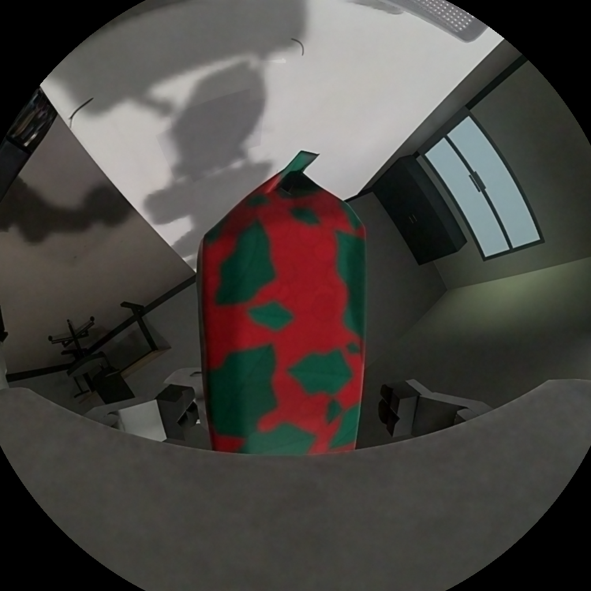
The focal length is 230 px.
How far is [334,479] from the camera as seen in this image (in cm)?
2.8

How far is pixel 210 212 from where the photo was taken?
436 mm

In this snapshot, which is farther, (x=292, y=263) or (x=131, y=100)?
(x=131, y=100)

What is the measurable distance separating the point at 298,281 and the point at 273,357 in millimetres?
28

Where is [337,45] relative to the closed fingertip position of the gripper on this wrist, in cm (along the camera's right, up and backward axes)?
(5.7, 36.2, -7.3)

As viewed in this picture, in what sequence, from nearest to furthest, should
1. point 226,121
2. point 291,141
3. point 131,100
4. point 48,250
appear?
point 131,100
point 226,121
point 291,141
point 48,250

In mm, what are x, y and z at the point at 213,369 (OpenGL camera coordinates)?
(-31, -28, -79)

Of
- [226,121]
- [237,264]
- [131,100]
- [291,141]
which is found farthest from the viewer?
[291,141]

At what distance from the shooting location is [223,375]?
77mm

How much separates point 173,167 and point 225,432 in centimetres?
32.5

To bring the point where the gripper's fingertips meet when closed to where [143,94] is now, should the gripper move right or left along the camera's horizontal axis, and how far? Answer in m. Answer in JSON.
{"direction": "left", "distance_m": 0.143}

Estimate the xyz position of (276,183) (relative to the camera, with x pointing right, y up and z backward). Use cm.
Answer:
(-0.8, 4.5, -8.3)

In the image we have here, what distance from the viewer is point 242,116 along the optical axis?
23.5 centimetres

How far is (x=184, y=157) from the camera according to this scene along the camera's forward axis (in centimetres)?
25.0

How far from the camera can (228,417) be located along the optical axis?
0.253 ft

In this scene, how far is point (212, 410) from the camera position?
0.261ft

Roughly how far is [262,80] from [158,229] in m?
0.314

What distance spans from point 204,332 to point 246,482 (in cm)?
6.4

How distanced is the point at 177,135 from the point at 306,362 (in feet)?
0.958

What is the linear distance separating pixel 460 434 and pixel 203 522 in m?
0.049

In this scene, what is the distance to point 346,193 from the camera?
33.80 inches

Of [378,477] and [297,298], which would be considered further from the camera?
[297,298]

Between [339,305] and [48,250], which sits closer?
[339,305]

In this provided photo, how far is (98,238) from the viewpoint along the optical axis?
3.541 feet

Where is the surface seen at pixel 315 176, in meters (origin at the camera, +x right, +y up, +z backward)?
(0.056, 0.322, -0.562)

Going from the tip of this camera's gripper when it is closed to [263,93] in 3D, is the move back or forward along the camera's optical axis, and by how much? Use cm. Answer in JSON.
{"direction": "forward", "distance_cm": 12.4}

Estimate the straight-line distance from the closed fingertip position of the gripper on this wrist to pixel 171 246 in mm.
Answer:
490
